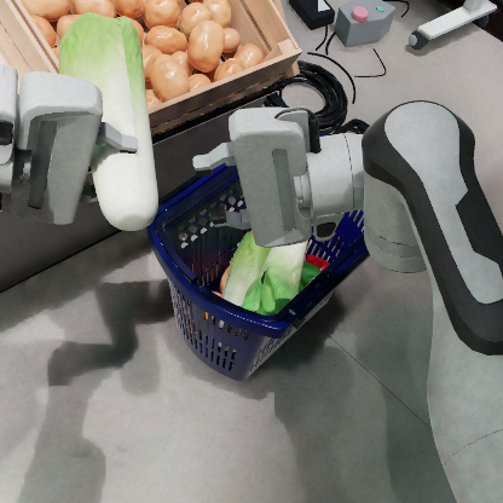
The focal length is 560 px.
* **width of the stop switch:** 0.15 meters.
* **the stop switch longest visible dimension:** 0.23 meters.
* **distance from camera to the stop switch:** 1.93 meters.
